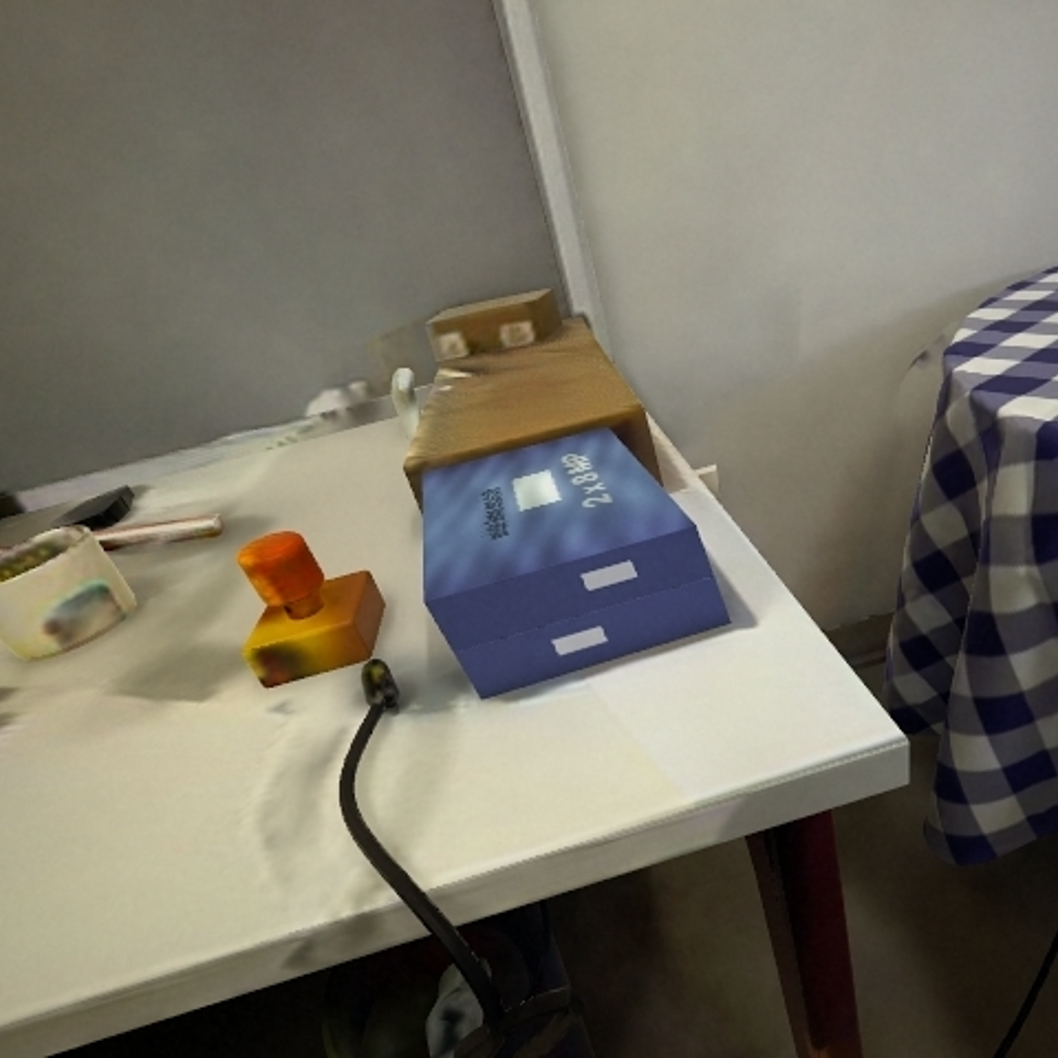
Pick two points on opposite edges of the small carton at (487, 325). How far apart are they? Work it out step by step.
Physical span ≈ 17.2 cm
Edge pixels: (428, 338), (559, 311)
Span in the image = √((559 - 428)² + (338 - 311)²) = 134 px
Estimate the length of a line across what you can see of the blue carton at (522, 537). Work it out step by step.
Physical span ≈ 14.7 cm
Edge pixels: (423, 567), (667, 495)
Span in the image = √((667 - 423)² + (567 - 495)²) = 254 px
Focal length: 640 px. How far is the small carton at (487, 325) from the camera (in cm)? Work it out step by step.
Distance = focal length · physical span / span in the image = 640 · 17.2 / 134 = 82.1 cm
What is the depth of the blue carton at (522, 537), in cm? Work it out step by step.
Distance = focal length · physical span / span in the image = 640 · 14.7 / 254 = 37.0 cm
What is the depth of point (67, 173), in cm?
73.1
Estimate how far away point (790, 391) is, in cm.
105.2
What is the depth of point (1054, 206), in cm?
99.5
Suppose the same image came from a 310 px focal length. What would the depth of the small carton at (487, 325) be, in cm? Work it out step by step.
Distance = focal length · physical span / span in the image = 310 · 17.2 / 134 = 39.8 cm
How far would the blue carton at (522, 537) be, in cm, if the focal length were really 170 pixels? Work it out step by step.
Distance = focal length · physical span / span in the image = 170 · 14.7 / 254 = 9.8 cm
